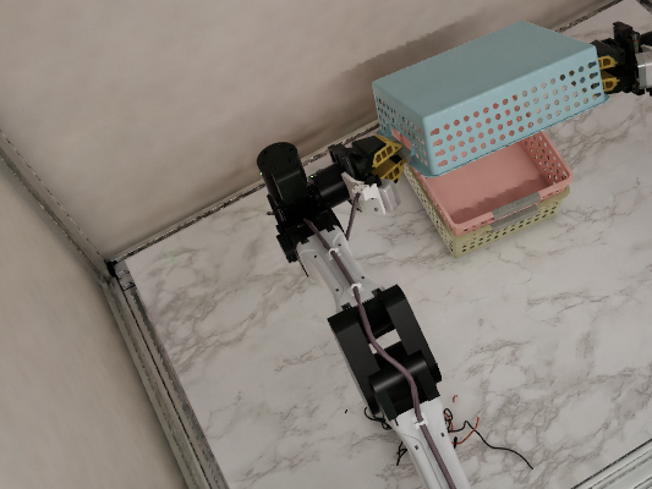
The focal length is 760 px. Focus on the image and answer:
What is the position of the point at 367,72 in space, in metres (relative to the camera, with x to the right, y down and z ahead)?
(0.074, -0.307, 1.354)

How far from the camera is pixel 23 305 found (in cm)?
84.0

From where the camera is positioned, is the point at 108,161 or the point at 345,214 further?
the point at 345,214

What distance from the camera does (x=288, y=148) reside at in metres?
1.026

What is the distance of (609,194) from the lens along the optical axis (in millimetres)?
1288

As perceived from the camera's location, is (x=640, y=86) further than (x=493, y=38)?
No

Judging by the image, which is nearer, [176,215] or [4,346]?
[4,346]

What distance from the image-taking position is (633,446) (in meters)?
1.081

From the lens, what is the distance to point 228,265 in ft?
4.322

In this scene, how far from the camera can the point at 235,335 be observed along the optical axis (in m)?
1.250

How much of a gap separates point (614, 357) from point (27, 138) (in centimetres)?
92.8

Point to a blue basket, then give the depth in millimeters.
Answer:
(477, 77), 1062 millimeters

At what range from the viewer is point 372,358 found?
83.4 centimetres

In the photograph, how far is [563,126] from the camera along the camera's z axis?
137.0 centimetres

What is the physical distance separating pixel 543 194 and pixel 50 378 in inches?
29.70

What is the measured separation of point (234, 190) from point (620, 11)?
0.833 m

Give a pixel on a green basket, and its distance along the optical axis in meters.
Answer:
(502, 225), 1.190 meters

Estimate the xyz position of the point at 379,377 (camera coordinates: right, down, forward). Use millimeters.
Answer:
(60, 147, 840)

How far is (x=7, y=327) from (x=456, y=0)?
0.940 metres
